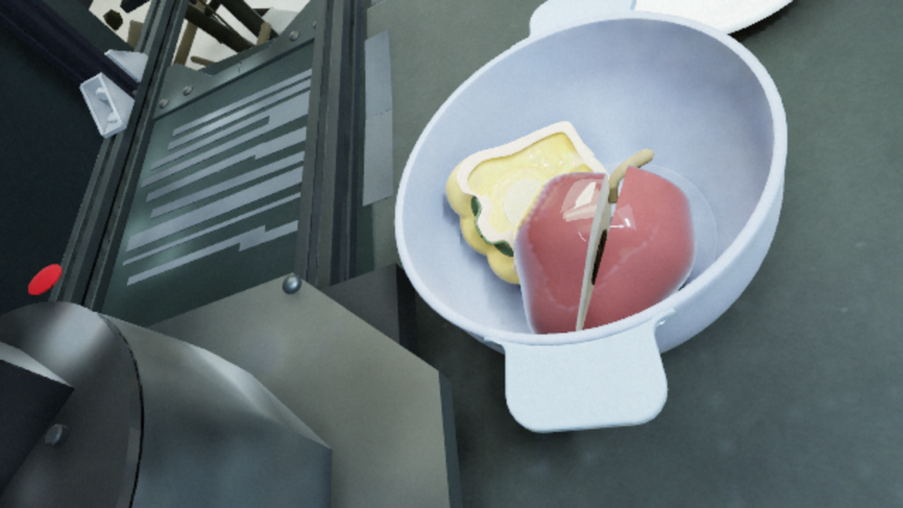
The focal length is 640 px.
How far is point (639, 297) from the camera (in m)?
0.179
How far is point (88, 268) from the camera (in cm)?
36.0
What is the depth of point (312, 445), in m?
0.193
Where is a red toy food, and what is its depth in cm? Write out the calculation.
Position in the image: (637, 275)
Opposite edges: (601, 236), (696, 253)
Size in the image = sqrt((696 - 601)^2 + (253 - 236)^2) = 97 px
Actual size: about 2.8 cm
Depth = focal length * actual size / size in the image = 640 * 2.8 / 97 = 18.5 cm
